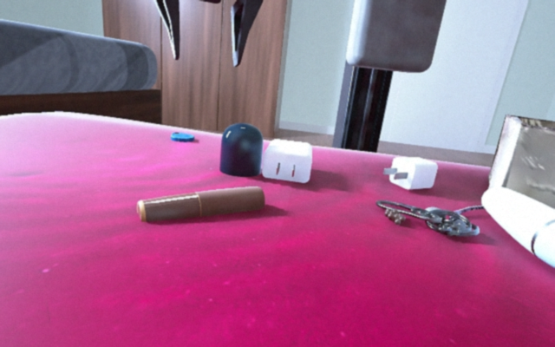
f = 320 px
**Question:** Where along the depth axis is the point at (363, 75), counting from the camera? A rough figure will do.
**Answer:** 78 cm.

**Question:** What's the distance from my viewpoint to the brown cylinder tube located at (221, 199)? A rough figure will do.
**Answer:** 18 cm.

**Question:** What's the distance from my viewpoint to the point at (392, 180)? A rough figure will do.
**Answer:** 30 cm.

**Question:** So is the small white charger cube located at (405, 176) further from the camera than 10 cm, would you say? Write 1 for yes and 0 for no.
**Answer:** 1

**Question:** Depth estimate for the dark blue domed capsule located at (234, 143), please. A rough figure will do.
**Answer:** 26 cm.

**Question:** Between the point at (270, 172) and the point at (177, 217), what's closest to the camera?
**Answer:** The point at (177, 217).

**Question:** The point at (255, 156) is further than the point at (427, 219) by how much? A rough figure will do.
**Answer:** 6 cm.

